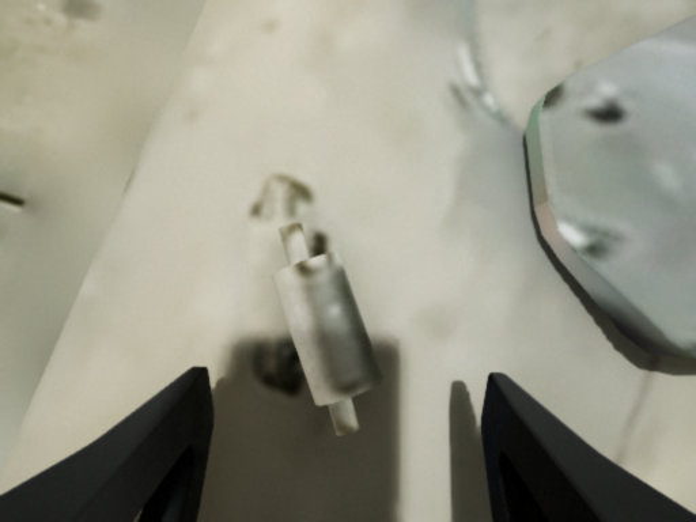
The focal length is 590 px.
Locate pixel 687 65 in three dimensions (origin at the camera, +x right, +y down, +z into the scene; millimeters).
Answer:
(76, -44, 132)

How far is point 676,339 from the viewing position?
0.400ft

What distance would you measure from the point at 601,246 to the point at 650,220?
0.037 ft

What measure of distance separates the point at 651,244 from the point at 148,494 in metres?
0.110

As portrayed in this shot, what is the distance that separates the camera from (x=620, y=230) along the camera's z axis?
0.129 m

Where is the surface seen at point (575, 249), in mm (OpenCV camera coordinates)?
(52, -3, 134)

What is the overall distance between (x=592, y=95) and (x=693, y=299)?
0.051 metres

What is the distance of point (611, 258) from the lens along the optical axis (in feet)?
0.427

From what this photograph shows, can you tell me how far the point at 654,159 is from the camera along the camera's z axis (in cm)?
13.0

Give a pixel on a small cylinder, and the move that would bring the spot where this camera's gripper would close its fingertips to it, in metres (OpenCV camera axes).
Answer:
(325,310), offset (-0.005, -0.015, 0.014)

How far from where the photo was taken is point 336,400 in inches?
5.13

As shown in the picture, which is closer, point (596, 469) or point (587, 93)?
point (596, 469)

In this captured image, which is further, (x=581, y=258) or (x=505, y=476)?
(x=581, y=258)

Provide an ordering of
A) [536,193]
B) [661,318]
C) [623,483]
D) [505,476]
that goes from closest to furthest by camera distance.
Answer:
1. [623,483]
2. [505,476]
3. [661,318]
4. [536,193]

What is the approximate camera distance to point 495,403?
107 millimetres

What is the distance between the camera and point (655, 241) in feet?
0.415

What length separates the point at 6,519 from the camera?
0.063 metres

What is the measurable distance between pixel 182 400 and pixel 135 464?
0.061 ft
